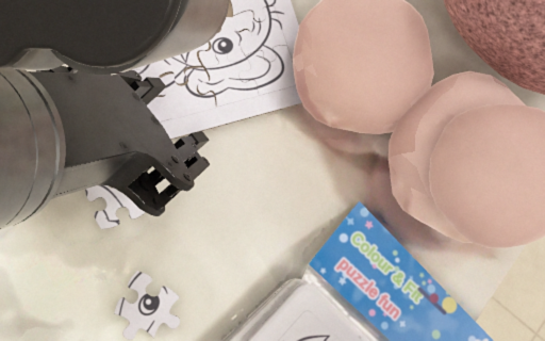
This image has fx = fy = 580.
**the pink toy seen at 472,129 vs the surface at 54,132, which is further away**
I'd go with the pink toy seen at 472,129.

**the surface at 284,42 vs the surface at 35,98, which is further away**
I'd go with the surface at 284,42.

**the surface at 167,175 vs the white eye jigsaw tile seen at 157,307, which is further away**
I'd go with the white eye jigsaw tile seen at 157,307.

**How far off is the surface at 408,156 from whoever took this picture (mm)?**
The surface at 408,156 sits about 341 mm away.

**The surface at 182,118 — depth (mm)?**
Somewhere near 367 mm.

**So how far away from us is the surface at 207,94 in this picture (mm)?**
The depth is 372 mm.

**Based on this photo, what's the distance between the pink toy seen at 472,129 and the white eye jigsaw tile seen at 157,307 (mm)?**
207 mm

